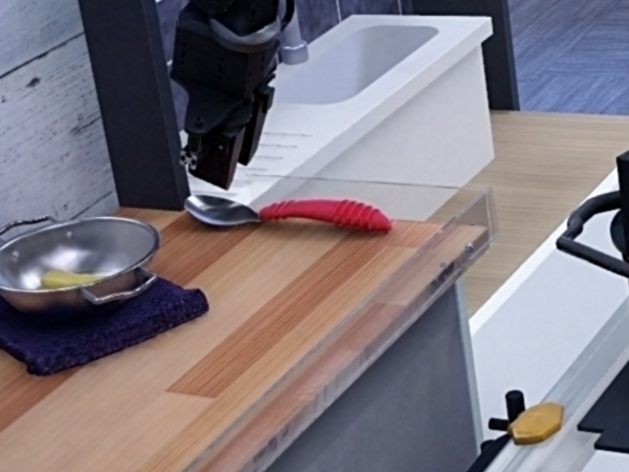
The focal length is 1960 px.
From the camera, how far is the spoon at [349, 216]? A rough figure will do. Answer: 1.14 m
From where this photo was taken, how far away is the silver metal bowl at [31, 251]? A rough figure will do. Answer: 1.10 m
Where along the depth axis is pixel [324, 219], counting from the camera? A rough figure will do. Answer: 1.14 m
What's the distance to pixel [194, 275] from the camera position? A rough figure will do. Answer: 1.12 m
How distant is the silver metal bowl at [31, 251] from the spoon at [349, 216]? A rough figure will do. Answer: 0.18 m
